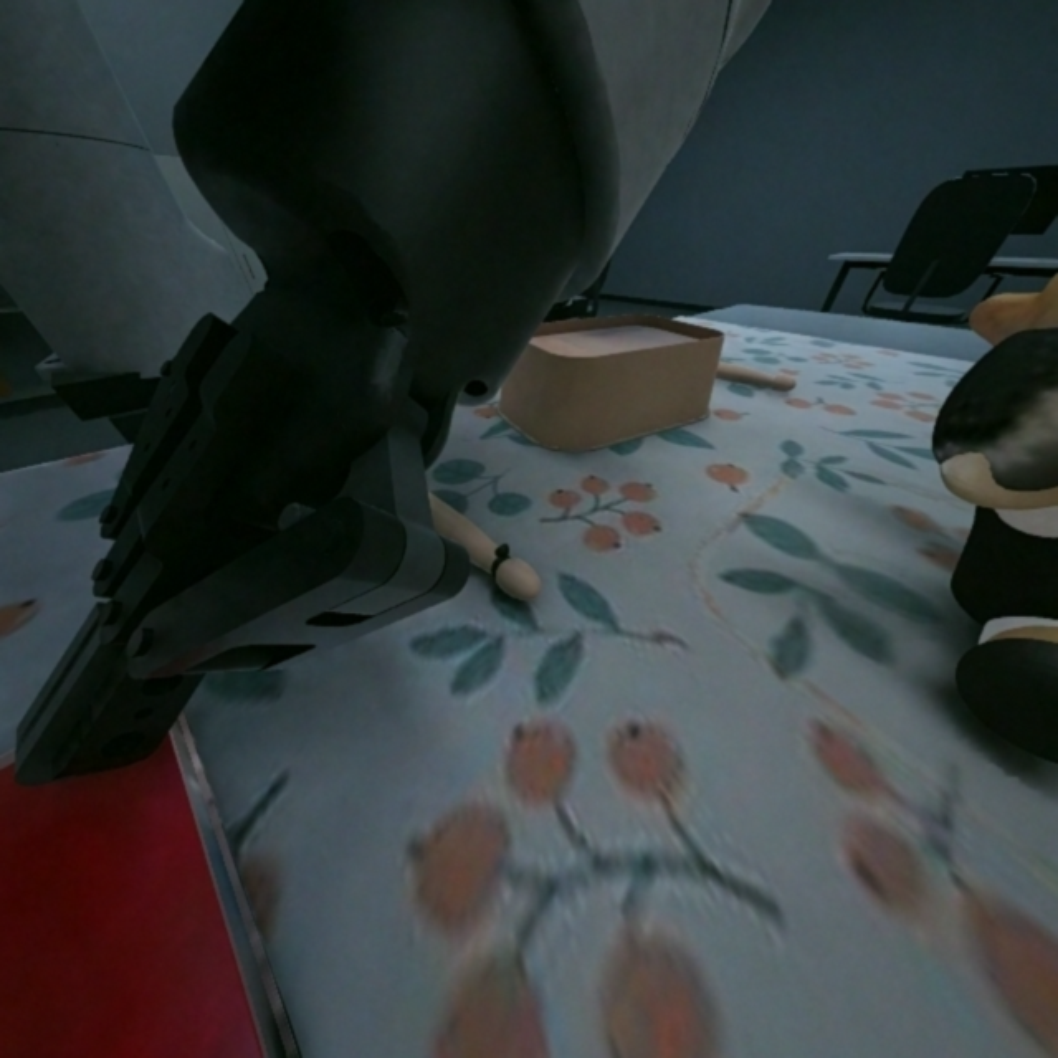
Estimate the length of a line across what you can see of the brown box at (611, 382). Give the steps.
Actual span: about 16.1 cm
Endpoints: (500, 393), (715, 373)
Span in pixels = sqrt((715 - 500)^2 + (393 - 373)^2) = 216 px
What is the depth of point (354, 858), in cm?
8.2
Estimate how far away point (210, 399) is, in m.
0.061
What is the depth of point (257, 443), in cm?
6.7
